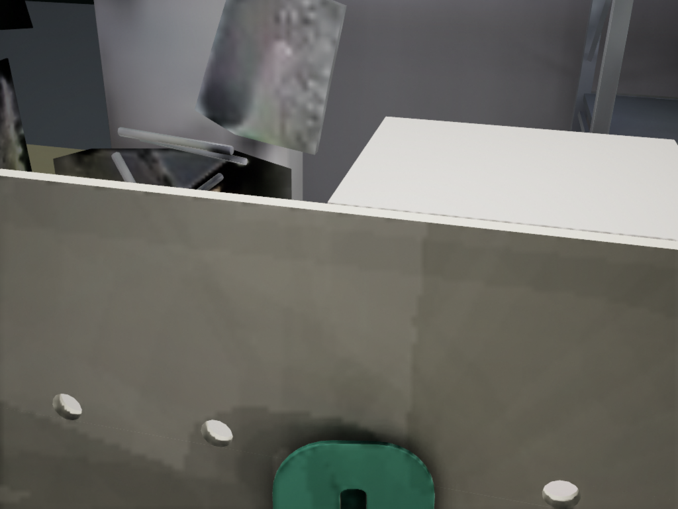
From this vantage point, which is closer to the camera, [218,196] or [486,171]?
[218,196]

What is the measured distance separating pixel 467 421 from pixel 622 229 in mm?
566

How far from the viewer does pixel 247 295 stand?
100 mm

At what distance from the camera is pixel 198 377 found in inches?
4.27

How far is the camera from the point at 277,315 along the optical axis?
10.0 centimetres

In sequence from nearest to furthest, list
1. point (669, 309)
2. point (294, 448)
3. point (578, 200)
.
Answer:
1. point (669, 309)
2. point (294, 448)
3. point (578, 200)

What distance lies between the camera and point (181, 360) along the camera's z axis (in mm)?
108

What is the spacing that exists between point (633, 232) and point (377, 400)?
1.864ft

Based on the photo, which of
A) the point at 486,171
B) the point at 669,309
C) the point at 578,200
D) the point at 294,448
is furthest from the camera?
the point at 486,171

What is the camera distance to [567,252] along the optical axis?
0.285 ft

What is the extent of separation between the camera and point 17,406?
0.395 feet

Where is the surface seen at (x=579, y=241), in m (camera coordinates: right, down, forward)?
(0.029, -0.002, 0.086)

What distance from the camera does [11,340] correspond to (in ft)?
0.375

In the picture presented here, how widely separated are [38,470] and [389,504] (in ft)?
0.210

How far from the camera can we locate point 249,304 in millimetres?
101

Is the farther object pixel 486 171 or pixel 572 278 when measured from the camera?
pixel 486 171

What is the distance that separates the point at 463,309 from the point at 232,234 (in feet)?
0.105

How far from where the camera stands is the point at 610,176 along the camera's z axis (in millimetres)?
741

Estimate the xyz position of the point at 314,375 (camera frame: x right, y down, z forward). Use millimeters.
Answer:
(-4, 17, 103)

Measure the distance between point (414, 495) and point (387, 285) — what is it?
0.031 meters

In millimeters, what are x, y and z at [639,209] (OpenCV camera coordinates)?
(275, -42, 662)

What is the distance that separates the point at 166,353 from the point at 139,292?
0.010 metres

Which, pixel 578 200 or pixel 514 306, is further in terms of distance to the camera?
pixel 578 200
